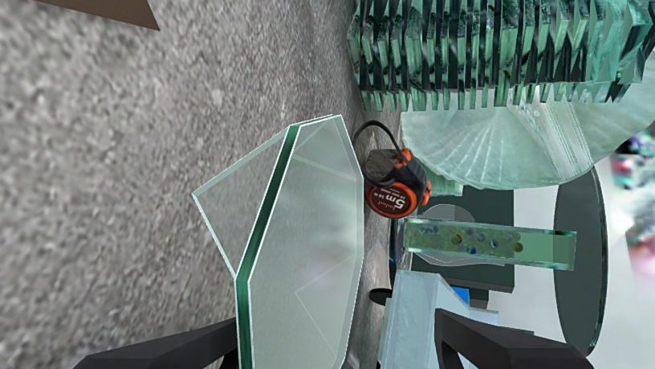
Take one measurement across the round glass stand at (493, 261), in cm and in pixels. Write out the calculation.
Real size ~ 27.3 cm
Edge pixels: (388, 261), (608, 261)
Apparent size = 608 - 388 = 220 px
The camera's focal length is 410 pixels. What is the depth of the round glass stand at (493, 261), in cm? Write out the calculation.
Depth = focal length * real size / apparent size = 410 * 27.3 / 220 = 50.9 cm
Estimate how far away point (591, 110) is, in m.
0.503
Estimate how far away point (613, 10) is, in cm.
30.8
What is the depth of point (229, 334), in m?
0.145
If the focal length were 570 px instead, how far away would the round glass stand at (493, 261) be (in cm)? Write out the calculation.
Depth = focal length * real size / apparent size = 570 * 27.3 / 220 = 70.7 cm
